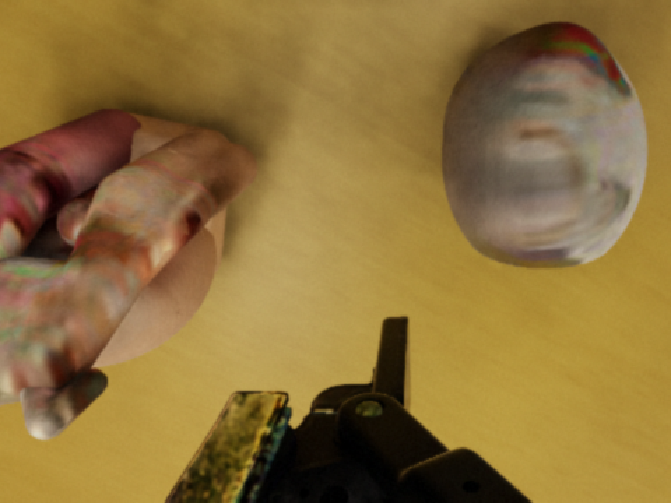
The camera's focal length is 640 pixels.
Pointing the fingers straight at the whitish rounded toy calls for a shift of 1.0 cm right and 4.7 cm up.
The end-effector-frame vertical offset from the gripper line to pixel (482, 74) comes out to 6.2 cm up.
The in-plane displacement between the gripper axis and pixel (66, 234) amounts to 13.8 cm left and 1.6 cm up.
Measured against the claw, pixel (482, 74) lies left.
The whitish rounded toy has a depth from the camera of 16.8 cm.
